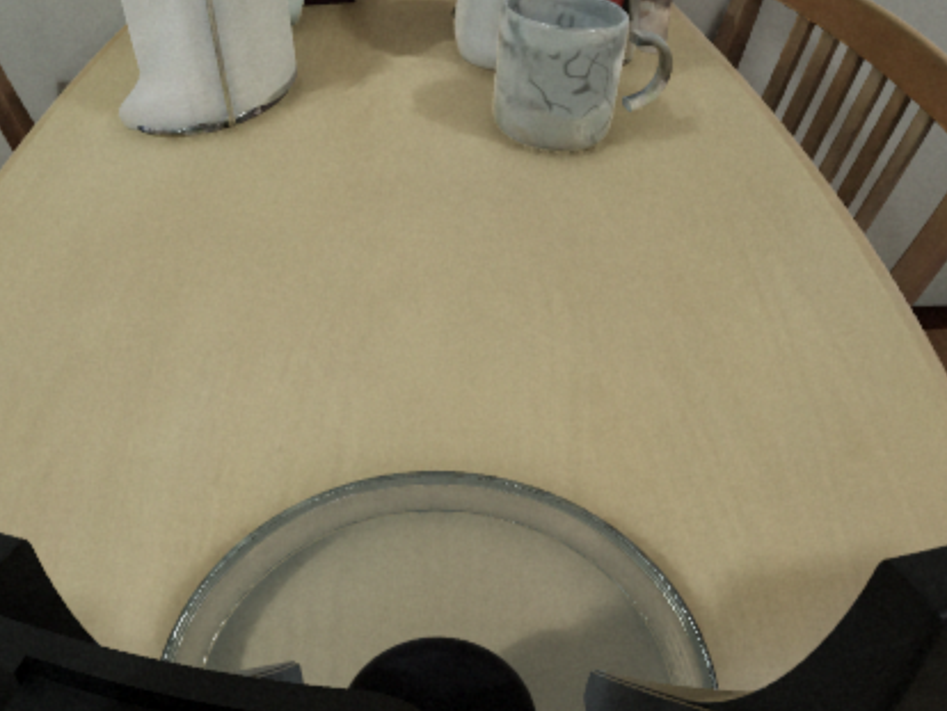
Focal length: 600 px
> What's the distance between the gripper's fingertips and the grey marbled mug seen at 550,90, in cm?
About 37.2cm straight-line.
> What's the distance between the gripper's fingertips and the point at 108,620, in cm?
About 17.4cm straight-line.
> What's the distance between the gripper's fingertips and the point at 328,378, in cm?
About 19.2cm straight-line.
> What's the distance between the gripper's fingertips and the point at 838,248, in cm?
About 41.1cm straight-line.
